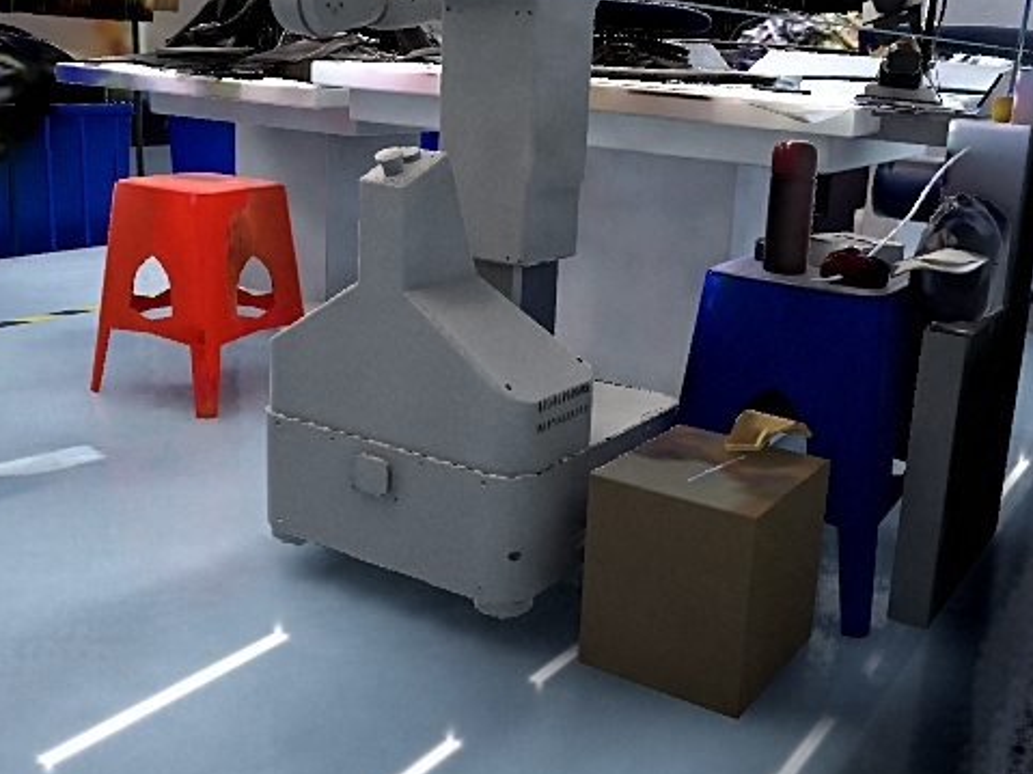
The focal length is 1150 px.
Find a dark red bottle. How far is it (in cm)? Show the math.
Pixel: (783, 246)
Edges: (783, 275), (797, 140)
Size in pixels = √((797 − 783)² + (275 − 140)²) = 136 px
Actual size ≈ 20.6 cm
Depth = focal length × actual size / size in pixels = 1150 × 20.6 / 136 = 174.2 cm
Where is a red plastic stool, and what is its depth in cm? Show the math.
Pixel: (149, 216)
Edges: (193, 381), (217, 174)
Size in pixels = √((217 − 193)² + (381 − 174)²) = 208 px
Actual size ≈ 47.9 cm
Depth = focal length × actual size / size in pixels = 1150 × 47.9 / 208 = 264.8 cm
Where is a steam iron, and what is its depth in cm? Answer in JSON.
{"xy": [904, 80], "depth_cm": 192.2}
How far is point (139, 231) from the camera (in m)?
2.483
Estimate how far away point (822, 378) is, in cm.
170.5
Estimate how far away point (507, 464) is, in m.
1.557
